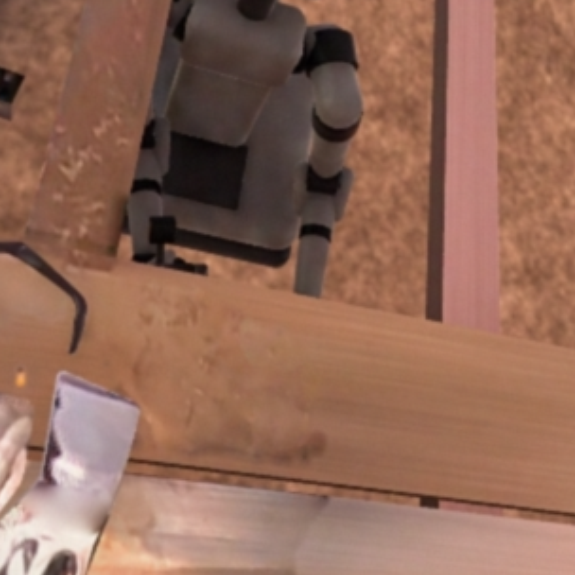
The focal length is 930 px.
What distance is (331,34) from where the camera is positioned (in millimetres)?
1590

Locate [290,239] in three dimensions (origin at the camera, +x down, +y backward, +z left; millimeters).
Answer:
(-102, -1935, -7)

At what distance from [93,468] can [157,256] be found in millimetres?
700

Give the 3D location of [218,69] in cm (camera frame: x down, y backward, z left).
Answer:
(-38.1, -161.1, 12.1)

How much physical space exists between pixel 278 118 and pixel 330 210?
29.1 cm

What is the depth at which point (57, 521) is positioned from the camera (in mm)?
879

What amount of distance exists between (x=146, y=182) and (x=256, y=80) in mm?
287

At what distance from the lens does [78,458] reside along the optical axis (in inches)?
35.33

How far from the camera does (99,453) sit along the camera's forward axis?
0.90 metres

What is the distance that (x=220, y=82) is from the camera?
5.581 feet

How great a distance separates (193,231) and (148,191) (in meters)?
0.23

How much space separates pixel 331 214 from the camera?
1834mm

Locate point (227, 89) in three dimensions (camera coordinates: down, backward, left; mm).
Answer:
(-367, -1721, 111)

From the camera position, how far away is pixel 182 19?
154.6 cm

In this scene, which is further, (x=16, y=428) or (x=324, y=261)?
(x=324, y=261)

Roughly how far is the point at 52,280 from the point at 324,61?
0.74 metres

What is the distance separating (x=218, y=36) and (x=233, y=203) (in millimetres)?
438

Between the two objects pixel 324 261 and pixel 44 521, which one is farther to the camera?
pixel 324 261

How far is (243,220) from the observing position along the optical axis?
190.2 centimetres

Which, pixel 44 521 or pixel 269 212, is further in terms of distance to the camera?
pixel 269 212

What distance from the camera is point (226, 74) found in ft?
5.33
